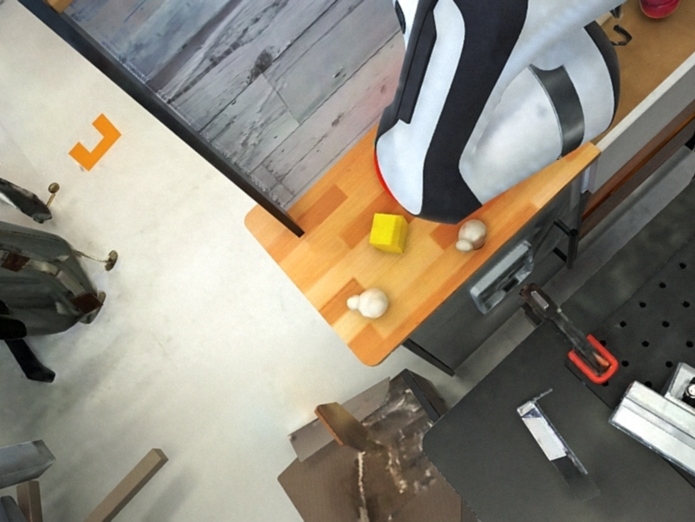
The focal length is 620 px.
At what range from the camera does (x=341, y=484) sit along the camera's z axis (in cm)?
105.3

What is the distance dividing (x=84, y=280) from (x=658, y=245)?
4.254ft

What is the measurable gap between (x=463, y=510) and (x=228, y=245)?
83.8cm

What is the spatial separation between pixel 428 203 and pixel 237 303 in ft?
3.617

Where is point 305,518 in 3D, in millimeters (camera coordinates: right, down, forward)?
(-72, 437, 1057)

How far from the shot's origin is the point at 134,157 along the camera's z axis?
169.1cm

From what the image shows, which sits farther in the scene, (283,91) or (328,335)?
(328,335)

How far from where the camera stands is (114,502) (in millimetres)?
1318

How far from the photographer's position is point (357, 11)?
68.5 cm

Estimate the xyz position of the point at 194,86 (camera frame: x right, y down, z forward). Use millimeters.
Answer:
(-151, -172, 614)

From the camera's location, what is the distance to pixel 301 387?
54.10 inches

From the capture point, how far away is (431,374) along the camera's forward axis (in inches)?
51.01

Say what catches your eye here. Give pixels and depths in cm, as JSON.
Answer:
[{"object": "yellow block", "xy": [393, 230], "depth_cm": 77.3}]

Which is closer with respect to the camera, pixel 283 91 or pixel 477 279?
pixel 283 91

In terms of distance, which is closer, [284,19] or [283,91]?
[284,19]

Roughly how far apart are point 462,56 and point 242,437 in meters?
1.223

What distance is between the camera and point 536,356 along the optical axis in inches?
23.37

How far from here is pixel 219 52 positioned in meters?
0.605
